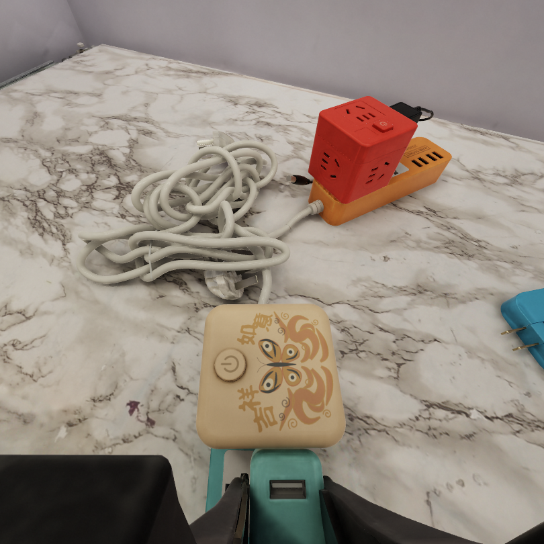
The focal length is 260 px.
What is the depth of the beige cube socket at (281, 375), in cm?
10.6
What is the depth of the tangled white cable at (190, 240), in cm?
21.0
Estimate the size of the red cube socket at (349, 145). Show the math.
Real span ≈ 8.2 cm
Edge pixels: (316, 129), (395, 169)
Apparent span = √((395 - 316)² + (169 - 129)²) = 89 px
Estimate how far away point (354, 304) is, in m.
0.23
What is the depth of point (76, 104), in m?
0.41
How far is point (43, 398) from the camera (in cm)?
18.6
